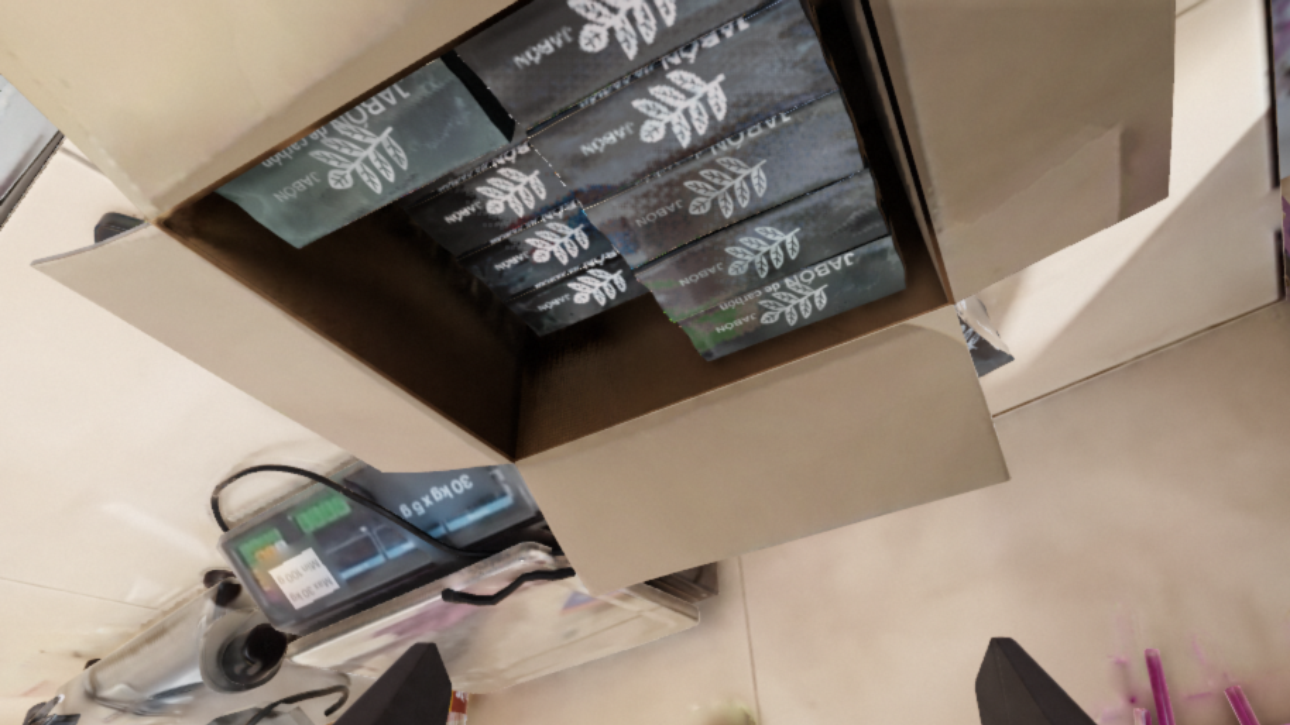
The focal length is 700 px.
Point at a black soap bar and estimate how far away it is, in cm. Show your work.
Location: (487, 208)
Endpoints: (471, 170), (505, 233)
Apparent span = √((505 - 471)² + (233 - 170)²) = 72 px
Physical span ≈ 3.5 cm
Depth = focal length × physical span / apparent span = 700 × 3.5 / 72 = 34.0 cm
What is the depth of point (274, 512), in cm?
63.3
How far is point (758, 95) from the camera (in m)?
0.23
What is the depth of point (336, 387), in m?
0.32
